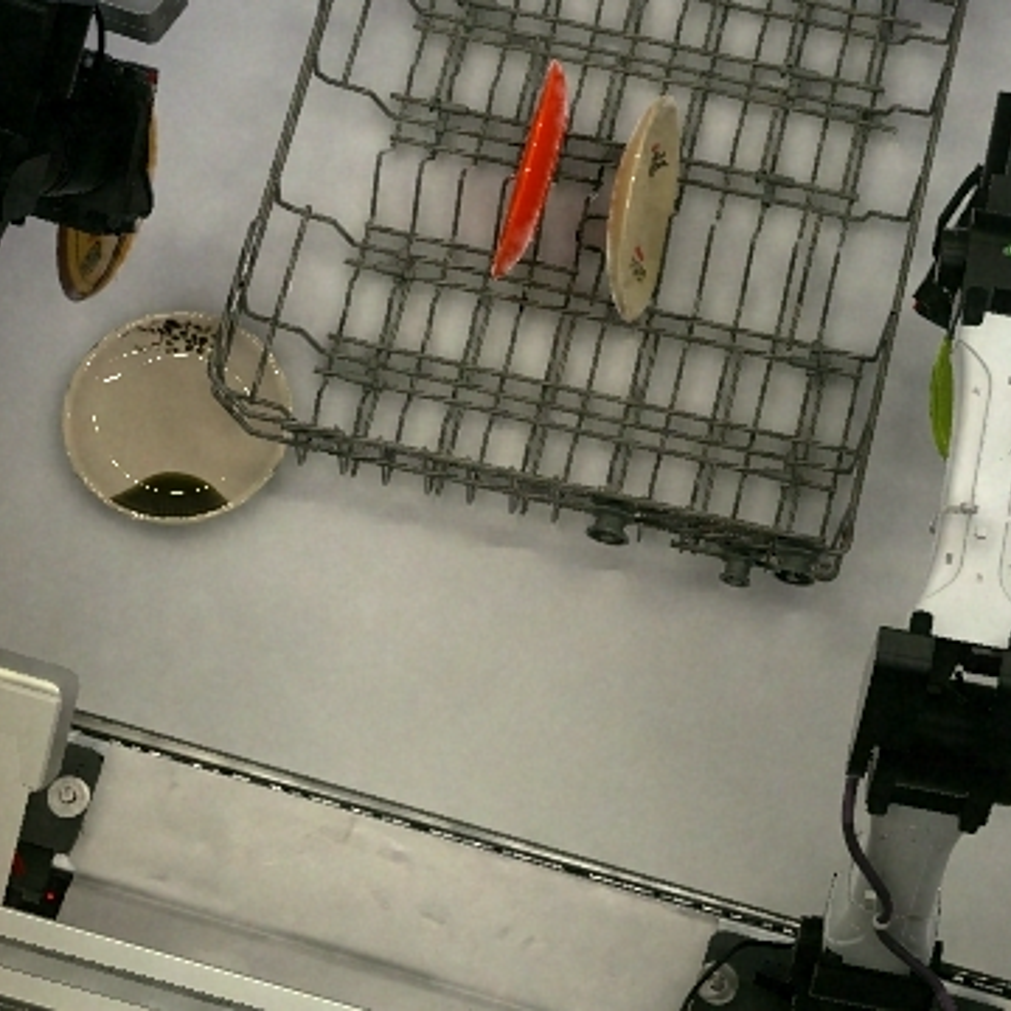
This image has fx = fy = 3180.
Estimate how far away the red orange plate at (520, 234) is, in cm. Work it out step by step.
Real size ~ 13.6 cm
Opposite edges: (507, 271), (563, 73)
Apparent size = sqrt((563 - 507)**2 + (271 - 73)**2) = 206 px
Depth = focal length * real size / apparent size = 3180 * 13.6 / 206 = 209.9 cm
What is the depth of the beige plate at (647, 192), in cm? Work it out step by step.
Real size ~ 14.5 cm
Opposite edges: (620, 311), (663, 95)
Apparent size = sqrt((663 - 620)**2 + (311 - 95)**2) = 220 px
Depth = focal length * real size / apparent size = 3180 * 14.5 / 220 = 209.6 cm
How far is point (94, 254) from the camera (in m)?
2.021
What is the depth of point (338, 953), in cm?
202.7
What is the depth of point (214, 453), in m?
2.134
